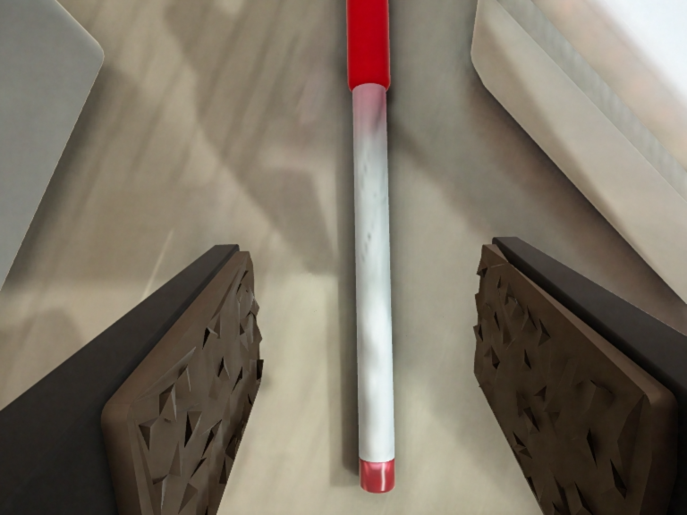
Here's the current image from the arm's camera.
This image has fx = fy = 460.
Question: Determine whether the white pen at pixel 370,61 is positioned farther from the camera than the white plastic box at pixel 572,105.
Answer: Yes.

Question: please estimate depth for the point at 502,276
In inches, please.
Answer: 2.6in.

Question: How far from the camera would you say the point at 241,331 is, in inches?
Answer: 2.7in.

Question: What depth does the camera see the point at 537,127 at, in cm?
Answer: 12.2cm.

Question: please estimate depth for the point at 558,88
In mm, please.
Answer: 99mm.

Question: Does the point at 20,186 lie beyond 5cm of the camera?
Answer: Yes.

